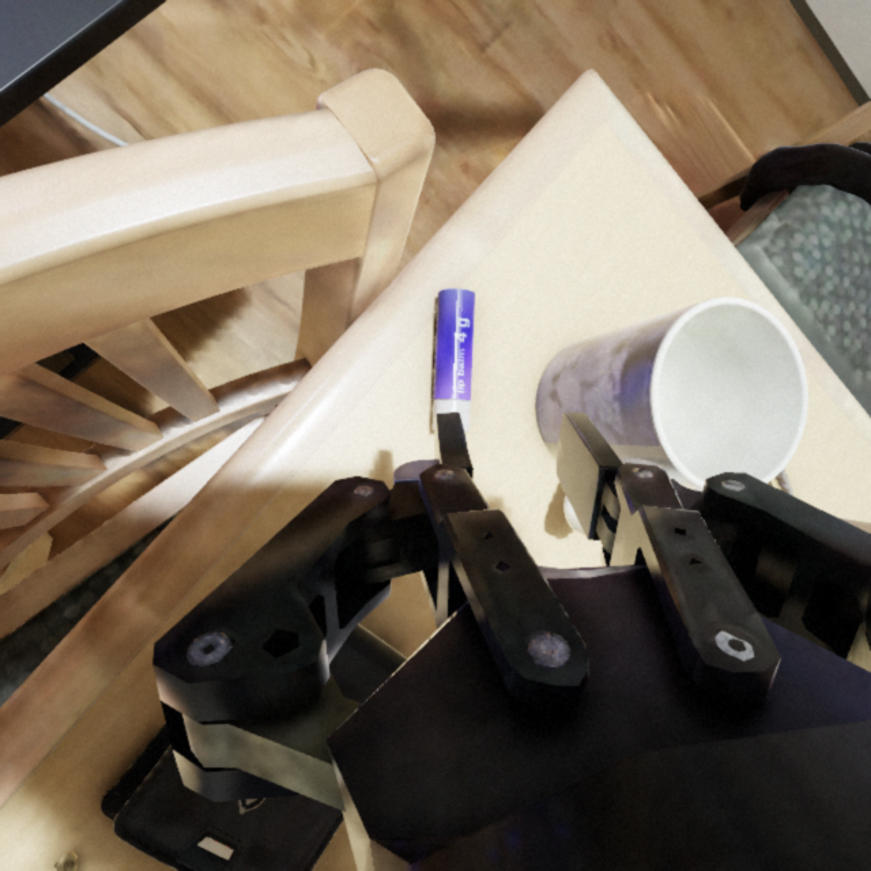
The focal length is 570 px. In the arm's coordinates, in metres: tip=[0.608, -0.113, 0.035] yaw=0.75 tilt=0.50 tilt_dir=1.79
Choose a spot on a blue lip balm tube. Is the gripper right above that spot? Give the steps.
Blue lip balm tube: at (455, 349)
Spot straight below the gripper: (411, 438)
Error right in the picture ≈ 0.017 m
Error up in the picture ≈ 0.042 m
Picture right, in the arm's axes = (cos(yaw), sin(yaw)) = (cos(0.75), sin(0.75)) = (0.732, 0.682)
Picture up, in the arm's axes = (-sin(yaw), cos(yaw)) = (-0.682, 0.732)
Move = error right * picture right + error up * picture up = 0.017 * (0.732, 0.682) + 0.042 * (-0.682, 0.732) = (-0.016, 0.042) m
Goal = tip + move = (0.608, -0.113) + (-0.016, 0.042) = (0.592, -0.071) m
Length of the move = sqrt((-0.016)^2 + 0.042^2) = 0.045 m
Lined up (within 0.02 m)? 0.045 >= 0.02, so no
